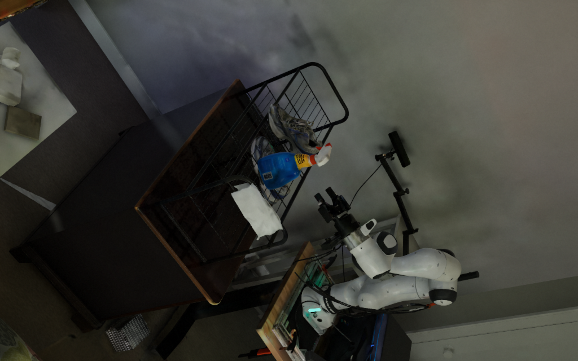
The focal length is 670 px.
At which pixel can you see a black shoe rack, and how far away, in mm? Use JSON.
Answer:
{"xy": [282, 241], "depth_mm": 2240}

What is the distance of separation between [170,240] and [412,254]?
34.27 inches

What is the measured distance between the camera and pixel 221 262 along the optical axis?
8.367ft

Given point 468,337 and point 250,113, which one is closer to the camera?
point 250,113

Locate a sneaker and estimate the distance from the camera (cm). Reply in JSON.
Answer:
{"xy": [281, 119], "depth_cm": 244.5}

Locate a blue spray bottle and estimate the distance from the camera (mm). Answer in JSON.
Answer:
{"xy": [283, 169], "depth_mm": 2308}

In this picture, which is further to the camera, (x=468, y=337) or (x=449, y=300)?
(x=468, y=337)

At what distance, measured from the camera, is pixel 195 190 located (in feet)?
7.319

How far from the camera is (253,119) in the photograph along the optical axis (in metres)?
2.967

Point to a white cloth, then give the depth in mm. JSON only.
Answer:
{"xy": [254, 201], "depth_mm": 2149}

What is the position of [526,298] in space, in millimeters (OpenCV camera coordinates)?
(1210, 598, 3424)

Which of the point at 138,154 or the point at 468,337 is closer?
the point at 138,154

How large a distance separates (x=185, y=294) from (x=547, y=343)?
206.2 cm

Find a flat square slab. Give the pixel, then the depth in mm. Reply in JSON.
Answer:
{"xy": [23, 123], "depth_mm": 2099}

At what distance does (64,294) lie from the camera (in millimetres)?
2755

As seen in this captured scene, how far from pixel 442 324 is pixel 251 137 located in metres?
1.937

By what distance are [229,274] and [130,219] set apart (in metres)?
0.444

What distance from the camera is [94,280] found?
267.0cm

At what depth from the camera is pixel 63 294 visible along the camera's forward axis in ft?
9.041

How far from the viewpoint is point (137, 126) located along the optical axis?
326.1 centimetres

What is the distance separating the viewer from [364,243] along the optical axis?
2.234 m

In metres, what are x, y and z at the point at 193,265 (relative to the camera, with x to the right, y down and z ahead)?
(-0.344, 0.307, 2.420)
